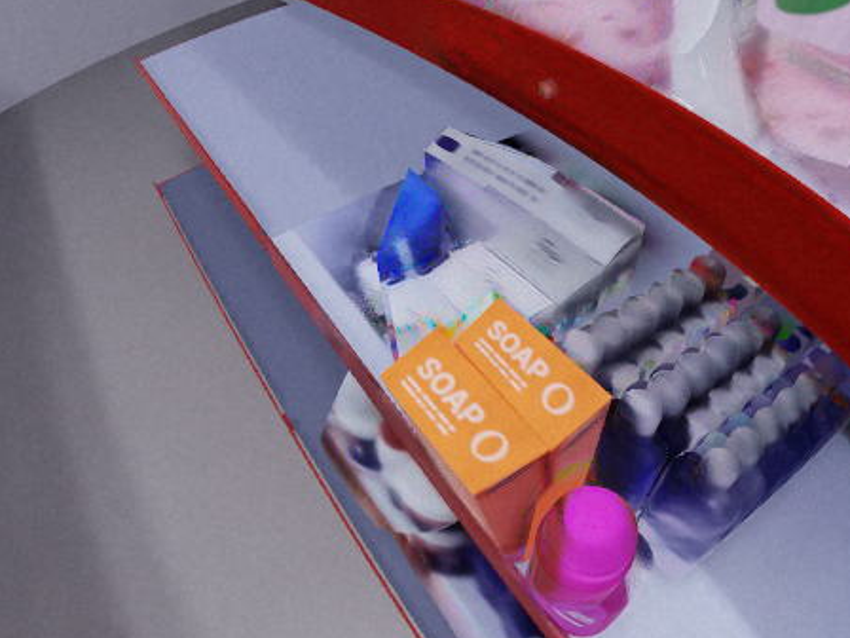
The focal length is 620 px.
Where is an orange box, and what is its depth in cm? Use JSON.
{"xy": [475, 426], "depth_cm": 34.2}
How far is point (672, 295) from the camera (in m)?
0.424
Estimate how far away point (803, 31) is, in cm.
18.0
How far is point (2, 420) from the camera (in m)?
1.160
